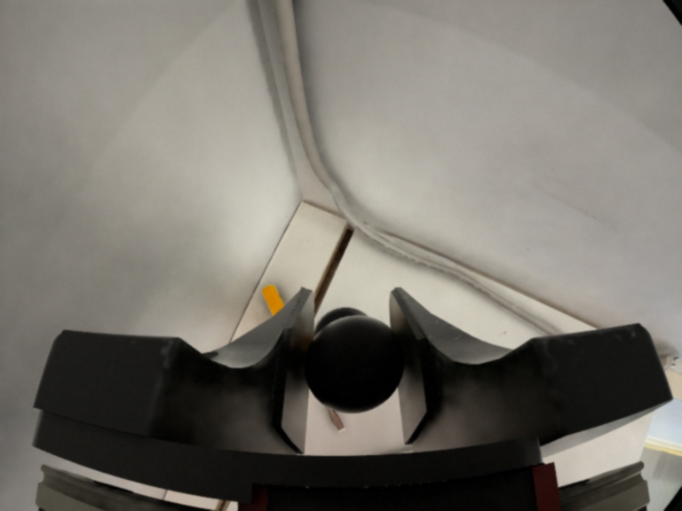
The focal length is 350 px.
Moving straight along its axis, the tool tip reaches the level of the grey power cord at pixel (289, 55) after 8.1 centimeters.
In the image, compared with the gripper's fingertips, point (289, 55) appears higher.
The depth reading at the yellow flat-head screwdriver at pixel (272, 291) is 28.5 centimeters.
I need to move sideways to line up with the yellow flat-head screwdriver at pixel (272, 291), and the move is 6.0 centimeters to the left.
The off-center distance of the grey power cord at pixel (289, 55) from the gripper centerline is 2.8 centimeters to the left.
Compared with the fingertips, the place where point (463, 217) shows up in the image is higher.
